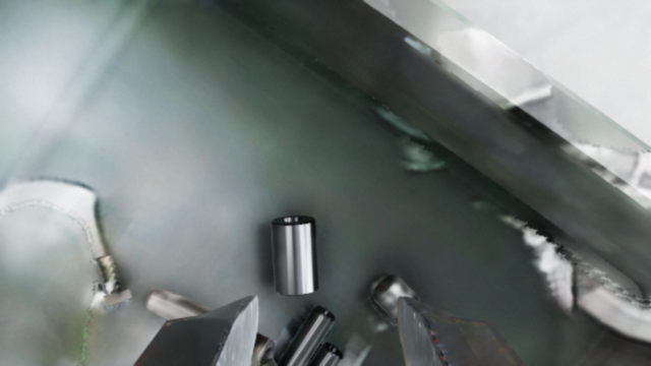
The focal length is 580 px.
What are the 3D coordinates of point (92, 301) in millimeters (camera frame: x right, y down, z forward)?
(-85, 43, 211)

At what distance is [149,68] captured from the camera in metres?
0.201

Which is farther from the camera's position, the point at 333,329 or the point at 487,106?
the point at 333,329

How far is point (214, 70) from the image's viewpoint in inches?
7.93

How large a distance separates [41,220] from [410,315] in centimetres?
15.2

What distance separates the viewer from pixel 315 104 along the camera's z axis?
20.3cm

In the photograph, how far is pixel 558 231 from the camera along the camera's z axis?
20.4cm

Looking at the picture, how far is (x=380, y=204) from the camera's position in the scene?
0.680ft

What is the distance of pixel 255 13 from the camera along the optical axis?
0.629 feet

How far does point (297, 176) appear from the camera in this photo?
20.6 centimetres

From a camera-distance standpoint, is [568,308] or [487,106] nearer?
[487,106]

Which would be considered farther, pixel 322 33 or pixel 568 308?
pixel 568 308

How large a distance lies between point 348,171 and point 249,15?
0.063 m

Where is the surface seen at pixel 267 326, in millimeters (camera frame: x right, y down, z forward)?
(-22, 53, 212)

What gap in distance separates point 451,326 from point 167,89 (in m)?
0.142

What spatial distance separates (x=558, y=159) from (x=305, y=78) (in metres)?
0.090

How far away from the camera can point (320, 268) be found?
21.0 centimetres
